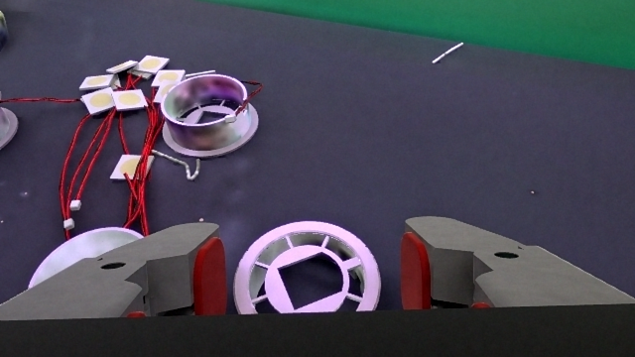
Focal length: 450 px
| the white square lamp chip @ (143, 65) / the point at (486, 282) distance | 28.9cm. |
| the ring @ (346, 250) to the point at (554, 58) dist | 23.1cm. |
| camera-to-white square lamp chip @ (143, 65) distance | 31.4cm. |
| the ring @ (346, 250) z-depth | 18.9cm. |
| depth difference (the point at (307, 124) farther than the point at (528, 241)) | 6.4cm. |
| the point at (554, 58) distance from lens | 31.5cm. |
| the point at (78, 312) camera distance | 8.5cm. |
